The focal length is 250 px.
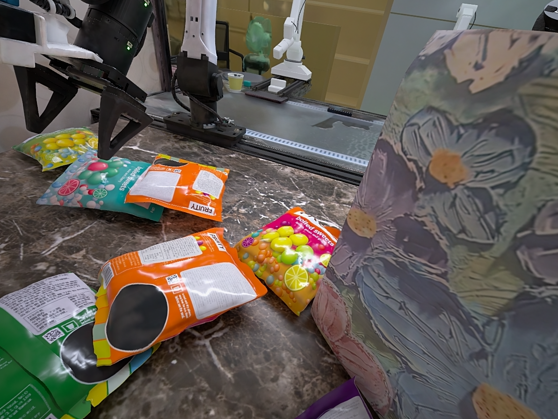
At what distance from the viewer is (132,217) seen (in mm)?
373

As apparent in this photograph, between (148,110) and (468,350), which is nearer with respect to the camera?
(468,350)

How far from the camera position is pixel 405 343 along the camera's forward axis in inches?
7.03

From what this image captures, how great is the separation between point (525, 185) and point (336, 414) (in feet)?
0.665

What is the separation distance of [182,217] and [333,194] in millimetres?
277

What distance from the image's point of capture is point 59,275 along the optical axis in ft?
0.815

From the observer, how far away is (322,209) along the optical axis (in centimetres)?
44.9

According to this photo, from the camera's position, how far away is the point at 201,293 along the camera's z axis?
0.247 m

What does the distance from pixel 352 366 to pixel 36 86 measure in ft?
2.584

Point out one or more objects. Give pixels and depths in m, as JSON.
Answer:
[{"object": "flat dark slab", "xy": [264, 96], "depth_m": 0.934}, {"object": "orange snack bag", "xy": [167, 178], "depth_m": 0.379}]

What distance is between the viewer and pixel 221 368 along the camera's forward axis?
235mm

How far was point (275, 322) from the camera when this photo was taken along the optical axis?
10.85 inches

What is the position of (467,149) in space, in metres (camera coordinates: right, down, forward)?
(0.087, -0.028, 0.116)

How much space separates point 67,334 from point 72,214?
22.3 centimetres

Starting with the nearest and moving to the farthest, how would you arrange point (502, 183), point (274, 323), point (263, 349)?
point (502, 183) < point (263, 349) < point (274, 323)

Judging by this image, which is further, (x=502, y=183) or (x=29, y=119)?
(x=29, y=119)

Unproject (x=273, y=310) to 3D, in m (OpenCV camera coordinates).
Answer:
(-0.006, 0.113, 0.286)

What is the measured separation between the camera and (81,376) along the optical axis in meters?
0.187
